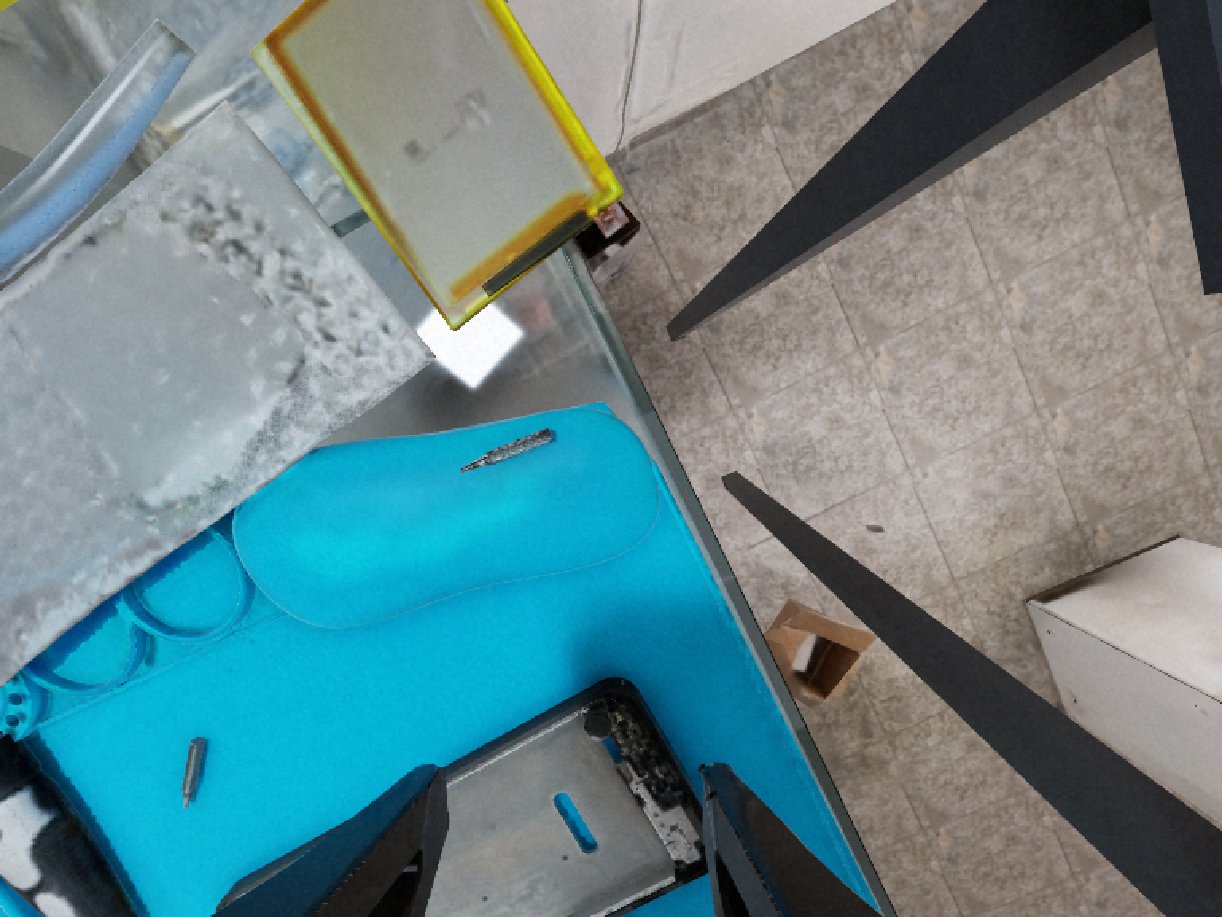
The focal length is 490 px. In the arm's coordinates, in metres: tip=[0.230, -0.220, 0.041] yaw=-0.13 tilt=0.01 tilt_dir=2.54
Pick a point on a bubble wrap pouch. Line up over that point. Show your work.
Bubble wrap pouch: pixel (101, 347)
Spot straight below the gripper: (590, 623)
Gap right in the picture: about -0.142 m
Gap up in the picture: about 0.086 m
Picture right, in the arm's axes = (cos(yaw), sin(yaw)) = (cos(-0.13), sin(-0.13)) = (0.992, -0.130)
Picture up, in the arm's axes = (-sin(yaw), cos(yaw)) = (0.130, 0.992)
Move = gap right * picture right + gap up * picture up = -0.142 * (0.992, -0.130) + 0.086 * (0.130, 0.992) = (-0.130, 0.104) m
Goal = tip + move = (0.230, -0.220) + (-0.130, 0.104) = (0.100, -0.116) m
Distance to move = sqrt((-0.130)^2 + 0.104^2) = 0.166 m
Lined up already (within 0.02 m)? 0.166 >= 0.02, so no
